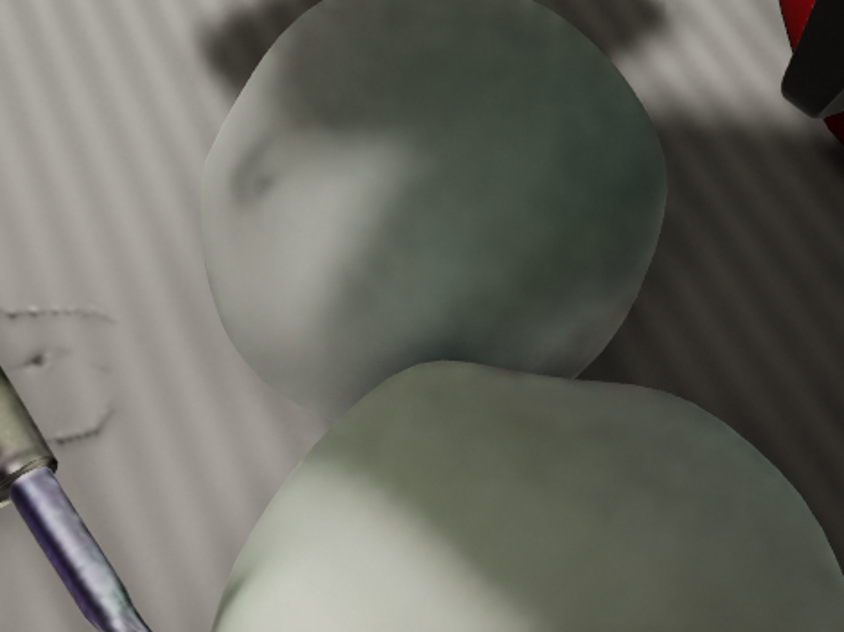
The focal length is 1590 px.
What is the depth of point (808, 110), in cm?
12.8
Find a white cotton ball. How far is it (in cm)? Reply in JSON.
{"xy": [455, 236], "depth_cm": 17.0}
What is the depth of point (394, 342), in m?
0.170
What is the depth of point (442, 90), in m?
0.177
